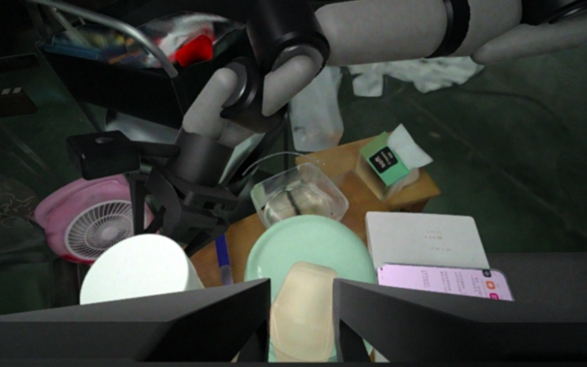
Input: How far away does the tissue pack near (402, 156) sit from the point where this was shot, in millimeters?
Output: From the lens, the tissue pack near (402, 156) is about 655 mm away.
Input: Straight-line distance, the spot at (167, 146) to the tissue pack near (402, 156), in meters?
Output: Taking depth into account, the spot at (167, 146) and the tissue pack near (402, 156) are 0.506 m apart.
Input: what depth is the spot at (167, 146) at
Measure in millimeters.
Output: From the viewpoint of this photo, the spot at (167, 146) is 286 mm away.
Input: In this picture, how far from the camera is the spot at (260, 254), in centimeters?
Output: Relative to the camera, the spot at (260, 254) sits at a depth of 14.3 cm.
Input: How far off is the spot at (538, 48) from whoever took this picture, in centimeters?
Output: The spot at (538, 48) lies at roughly 30.9 cm from the camera.
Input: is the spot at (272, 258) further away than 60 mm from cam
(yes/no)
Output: Yes.
